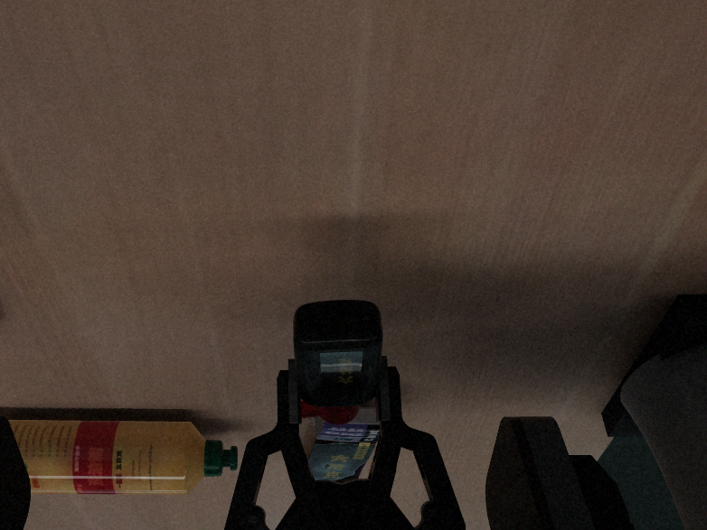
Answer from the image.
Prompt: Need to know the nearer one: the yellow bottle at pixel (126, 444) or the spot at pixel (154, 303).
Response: The spot at pixel (154, 303).

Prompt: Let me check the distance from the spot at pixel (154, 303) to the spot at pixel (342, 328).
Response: 0.162 metres.

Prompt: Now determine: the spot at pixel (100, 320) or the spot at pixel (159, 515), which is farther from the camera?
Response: The spot at pixel (159, 515).

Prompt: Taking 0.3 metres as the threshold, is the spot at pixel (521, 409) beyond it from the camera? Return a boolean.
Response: True

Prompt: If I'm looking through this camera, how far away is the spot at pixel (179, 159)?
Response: 0.395 metres.

